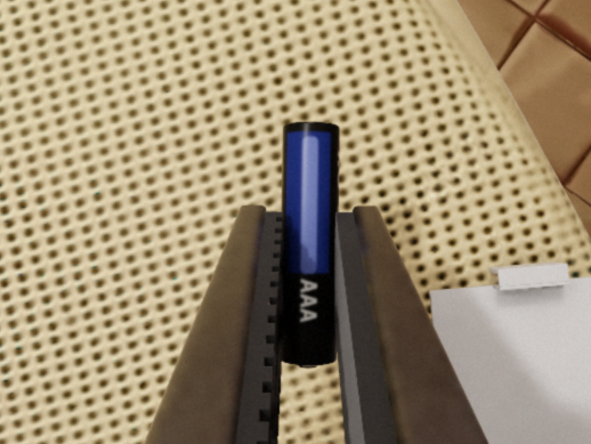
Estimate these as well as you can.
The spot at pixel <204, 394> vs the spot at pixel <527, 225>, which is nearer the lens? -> the spot at pixel <204, 394>
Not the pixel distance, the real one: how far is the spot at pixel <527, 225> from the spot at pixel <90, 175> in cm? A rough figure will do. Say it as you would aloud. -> thirteen centimetres
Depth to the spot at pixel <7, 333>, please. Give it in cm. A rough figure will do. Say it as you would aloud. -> seventeen centimetres
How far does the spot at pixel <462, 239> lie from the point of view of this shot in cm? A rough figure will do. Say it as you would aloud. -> seventeen centimetres
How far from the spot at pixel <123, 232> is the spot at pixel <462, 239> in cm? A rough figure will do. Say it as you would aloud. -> ten centimetres
